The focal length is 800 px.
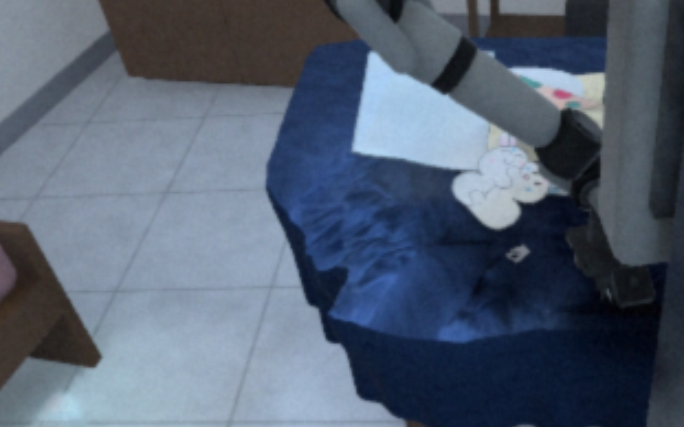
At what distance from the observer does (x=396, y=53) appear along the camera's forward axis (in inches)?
32.08

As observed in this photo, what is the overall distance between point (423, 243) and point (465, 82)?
36.7 centimetres

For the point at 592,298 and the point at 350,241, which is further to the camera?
the point at 350,241

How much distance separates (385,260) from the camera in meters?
1.164

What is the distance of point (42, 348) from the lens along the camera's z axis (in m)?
2.116

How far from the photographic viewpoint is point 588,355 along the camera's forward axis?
1.047 metres

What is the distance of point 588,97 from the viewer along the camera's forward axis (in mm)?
1411

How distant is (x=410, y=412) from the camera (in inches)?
48.08

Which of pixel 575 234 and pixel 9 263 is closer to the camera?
pixel 575 234

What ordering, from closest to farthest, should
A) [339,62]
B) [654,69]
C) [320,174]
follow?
[654,69] < [320,174] < [339,62]

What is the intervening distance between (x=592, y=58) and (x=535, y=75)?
13.2cm

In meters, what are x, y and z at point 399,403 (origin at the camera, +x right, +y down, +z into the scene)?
(0.087, 0.291, 1.212)

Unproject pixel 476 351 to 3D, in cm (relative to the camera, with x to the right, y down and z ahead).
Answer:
(18.2, 18.7, 107.3)

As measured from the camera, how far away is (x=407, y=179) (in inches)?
50.96

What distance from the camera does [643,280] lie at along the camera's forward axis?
89.6cm

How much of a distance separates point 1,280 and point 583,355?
131.0cm

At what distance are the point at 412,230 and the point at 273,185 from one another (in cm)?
31.1
